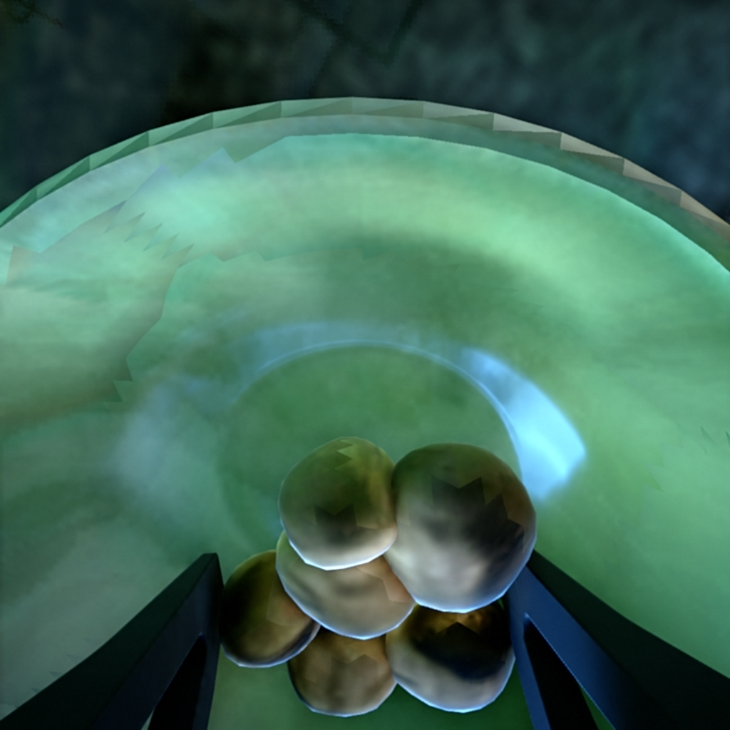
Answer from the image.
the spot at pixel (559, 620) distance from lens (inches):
3
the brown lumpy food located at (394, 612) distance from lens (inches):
3
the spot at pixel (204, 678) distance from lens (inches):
4
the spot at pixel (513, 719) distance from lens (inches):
5
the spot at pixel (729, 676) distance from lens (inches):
4
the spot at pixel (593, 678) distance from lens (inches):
3
